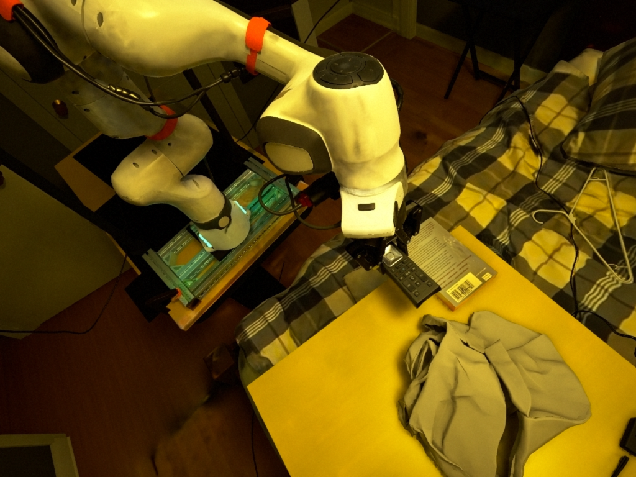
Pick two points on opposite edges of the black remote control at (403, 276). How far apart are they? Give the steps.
True span ≈ 5.0 cm
Endpoints: (396, 284), (416, 264)
Span in pixels = √((416 − 396)² + (284 − 264)²) = 28 px
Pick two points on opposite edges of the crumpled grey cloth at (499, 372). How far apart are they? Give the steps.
True span ≈ 27.3 cm
Endpoints: (419, 442), (545, 333)
Span in pixels = √((545 − 419)² + (442 − 333)²) = 167 px
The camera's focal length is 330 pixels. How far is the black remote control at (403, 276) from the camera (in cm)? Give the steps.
Distance = focal length × true span ÷ span in pixels = 330 × 5.0 ÷ 28 = 58.9 cm
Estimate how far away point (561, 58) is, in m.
1.600
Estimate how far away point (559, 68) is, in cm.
138.4
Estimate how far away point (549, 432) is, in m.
0.426
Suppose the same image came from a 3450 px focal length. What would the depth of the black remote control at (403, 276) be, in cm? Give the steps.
Distance = focal length × true span ÷ span in pixels = 3450 × 5.0 ÷ 28 = 616.1 cm
